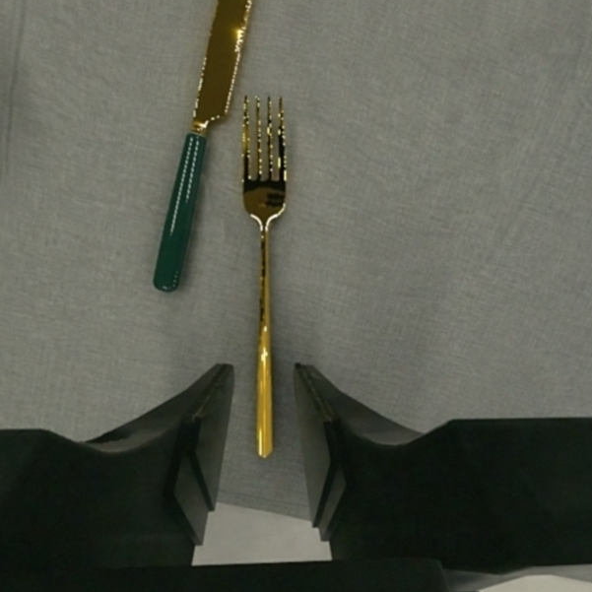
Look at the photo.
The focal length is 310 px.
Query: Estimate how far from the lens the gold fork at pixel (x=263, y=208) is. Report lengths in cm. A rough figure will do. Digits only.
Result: 17
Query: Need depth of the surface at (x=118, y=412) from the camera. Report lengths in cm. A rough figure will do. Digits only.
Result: 20
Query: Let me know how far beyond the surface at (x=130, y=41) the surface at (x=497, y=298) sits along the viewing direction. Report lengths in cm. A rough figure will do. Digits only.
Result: 5
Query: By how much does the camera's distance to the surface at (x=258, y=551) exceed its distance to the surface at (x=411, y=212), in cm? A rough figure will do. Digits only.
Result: 6
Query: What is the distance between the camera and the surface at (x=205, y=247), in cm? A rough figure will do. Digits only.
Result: 18
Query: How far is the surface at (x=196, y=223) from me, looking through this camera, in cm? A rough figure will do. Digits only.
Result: 17
